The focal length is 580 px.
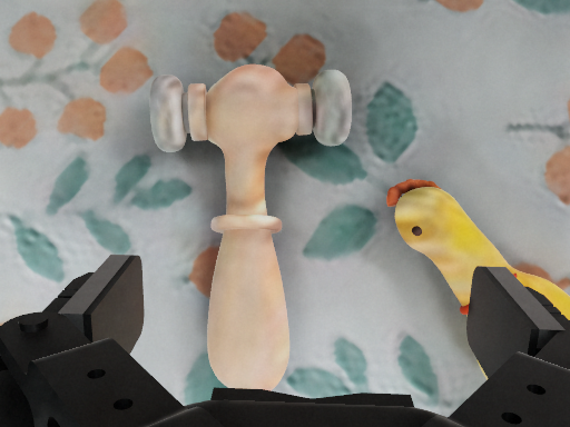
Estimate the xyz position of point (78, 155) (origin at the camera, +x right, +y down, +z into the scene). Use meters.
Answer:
(-0.089, -0.025, 0.248)

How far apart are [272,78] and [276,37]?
0.04 meters

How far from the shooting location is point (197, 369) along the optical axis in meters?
0.23

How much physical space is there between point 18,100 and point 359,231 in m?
0.16

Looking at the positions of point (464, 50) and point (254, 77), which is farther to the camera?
point (464, 50)

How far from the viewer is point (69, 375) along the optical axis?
0.08 meters

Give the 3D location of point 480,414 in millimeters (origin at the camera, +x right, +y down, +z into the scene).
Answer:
(25, 26, 75)

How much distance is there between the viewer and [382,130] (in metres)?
0.25

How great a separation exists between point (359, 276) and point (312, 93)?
7.6 cm

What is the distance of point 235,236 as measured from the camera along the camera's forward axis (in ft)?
0.71

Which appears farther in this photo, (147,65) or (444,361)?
(147,65)

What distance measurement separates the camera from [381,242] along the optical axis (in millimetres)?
240

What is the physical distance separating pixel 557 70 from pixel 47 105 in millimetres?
222

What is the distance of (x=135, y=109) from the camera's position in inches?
9.86

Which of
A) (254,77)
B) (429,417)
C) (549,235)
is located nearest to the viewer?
(429,417)

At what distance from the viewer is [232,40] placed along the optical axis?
25.5 cm

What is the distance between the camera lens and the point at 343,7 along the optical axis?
10.11 inches
